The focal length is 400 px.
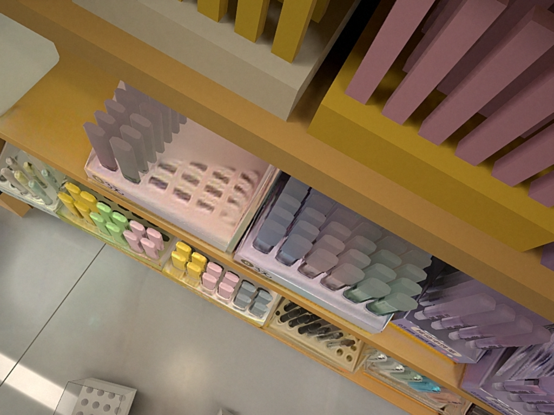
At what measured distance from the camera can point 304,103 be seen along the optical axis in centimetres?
26.6

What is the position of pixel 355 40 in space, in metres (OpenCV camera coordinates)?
(0.059, -0.125, 0.297)

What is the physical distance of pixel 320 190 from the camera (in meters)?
0.270

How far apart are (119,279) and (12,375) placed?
0.213 meters

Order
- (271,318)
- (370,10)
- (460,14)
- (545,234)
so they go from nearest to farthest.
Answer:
1. (460,14)
2. (545,234)
3. (370,10)
4. (271,318)

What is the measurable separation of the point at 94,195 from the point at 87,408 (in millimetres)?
325

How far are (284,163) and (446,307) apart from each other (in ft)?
0.758

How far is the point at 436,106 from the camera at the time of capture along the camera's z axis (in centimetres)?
24.6

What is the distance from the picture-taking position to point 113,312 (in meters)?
0.696

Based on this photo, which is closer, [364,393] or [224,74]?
[224,74]

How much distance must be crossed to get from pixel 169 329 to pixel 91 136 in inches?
17.32

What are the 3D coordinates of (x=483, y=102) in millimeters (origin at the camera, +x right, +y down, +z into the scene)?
(103, -52, 197)

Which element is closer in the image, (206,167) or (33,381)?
(206,167)

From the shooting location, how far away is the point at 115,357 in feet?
2.203

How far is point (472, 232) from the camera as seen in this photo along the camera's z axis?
0.839 feet

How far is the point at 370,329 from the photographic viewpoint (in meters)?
0.432

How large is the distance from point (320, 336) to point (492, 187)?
0.415 meters

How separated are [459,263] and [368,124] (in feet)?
0.377

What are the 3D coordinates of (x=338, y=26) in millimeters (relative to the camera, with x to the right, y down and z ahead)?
(40, -118, 257)

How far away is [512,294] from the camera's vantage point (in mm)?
266

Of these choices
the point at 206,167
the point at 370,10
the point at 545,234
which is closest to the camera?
the point at 545,234

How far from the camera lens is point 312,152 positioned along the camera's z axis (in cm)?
25.3

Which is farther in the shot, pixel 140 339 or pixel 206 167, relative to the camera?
pixel 140 339
